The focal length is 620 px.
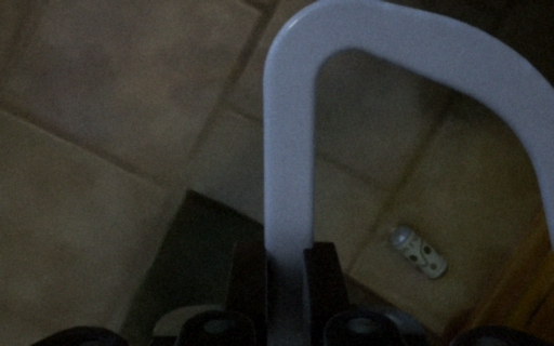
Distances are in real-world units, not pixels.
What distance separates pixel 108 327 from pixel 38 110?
36.9 cm

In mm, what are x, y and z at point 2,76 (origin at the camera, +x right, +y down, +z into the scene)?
(-407, -144, 916)

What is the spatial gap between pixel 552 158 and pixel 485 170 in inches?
34.66

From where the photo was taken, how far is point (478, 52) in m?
0.121

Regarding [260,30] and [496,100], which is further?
[260,30]

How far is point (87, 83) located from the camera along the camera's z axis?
921mm

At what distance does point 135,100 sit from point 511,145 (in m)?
0.580

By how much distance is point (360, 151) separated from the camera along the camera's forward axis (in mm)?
954

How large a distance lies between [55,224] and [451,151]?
0.631 m

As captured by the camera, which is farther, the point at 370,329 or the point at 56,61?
the point at 56,61

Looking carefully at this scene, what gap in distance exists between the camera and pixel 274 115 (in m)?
0.123

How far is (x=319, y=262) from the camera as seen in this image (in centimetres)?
12.5

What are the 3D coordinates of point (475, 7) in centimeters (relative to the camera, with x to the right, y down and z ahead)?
(29.1, -24.3, 90.4)

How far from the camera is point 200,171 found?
95.7 cm

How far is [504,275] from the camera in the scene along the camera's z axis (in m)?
0.934

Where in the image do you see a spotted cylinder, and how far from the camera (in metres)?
(409,239), 0.952 metres

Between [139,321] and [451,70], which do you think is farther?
[139,321]

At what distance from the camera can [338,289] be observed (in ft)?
0.370
